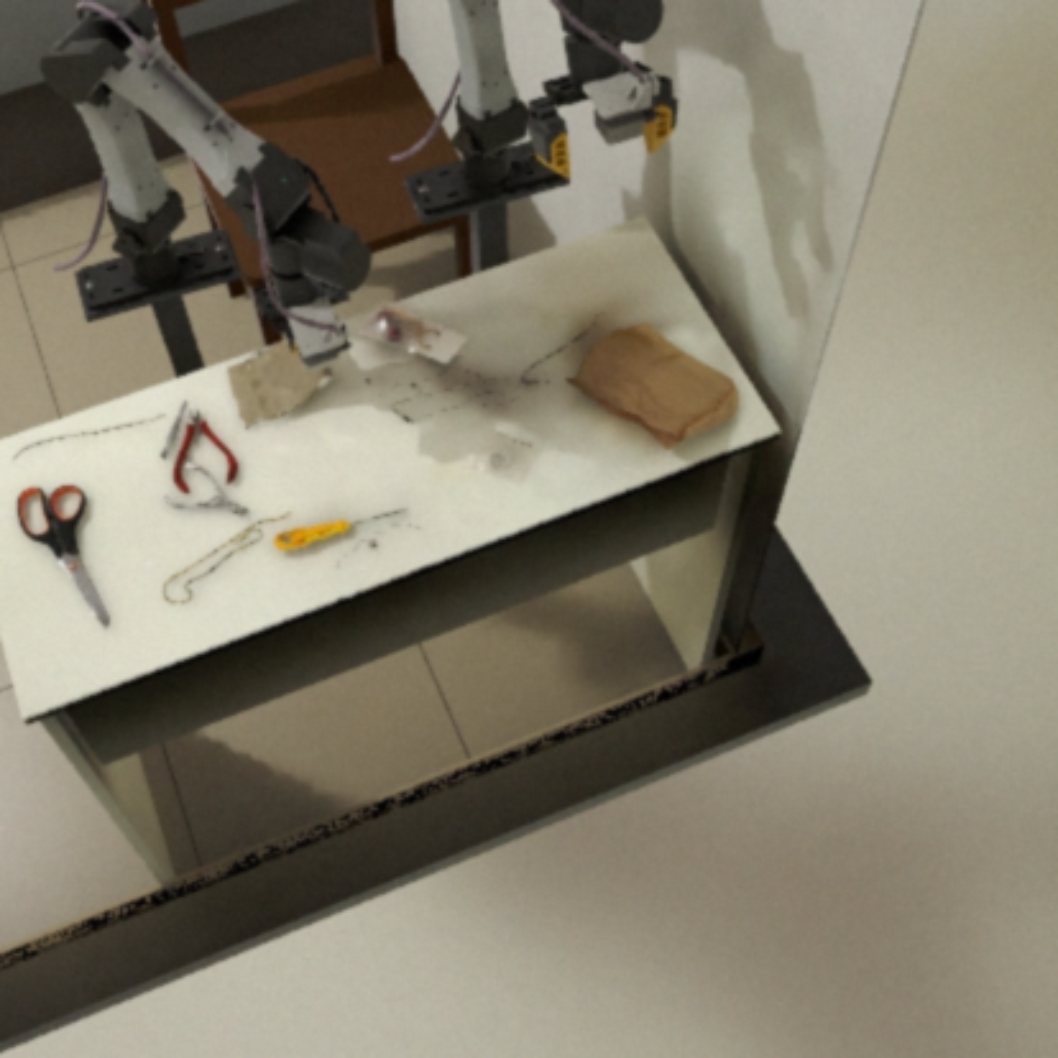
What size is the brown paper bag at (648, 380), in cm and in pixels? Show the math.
Real span ≈ 18.0 cm
Endpoints: (592, 343), (717, 426)
Apparent span = √((717 - 592)² + (426 - 343)²) = 150 px
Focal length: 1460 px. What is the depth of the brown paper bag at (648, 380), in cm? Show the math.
Distance = focal length × real span / apparent span = 1460 × 18.0 / 150 = 175.2 cm
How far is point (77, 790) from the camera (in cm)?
233.4
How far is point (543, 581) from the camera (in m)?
1.93
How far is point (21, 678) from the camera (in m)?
1.63
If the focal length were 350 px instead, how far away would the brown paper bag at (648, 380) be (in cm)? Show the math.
Distance = focal length × real span / apparent span = 350 × 18.0 / 150 = 42.0 cm
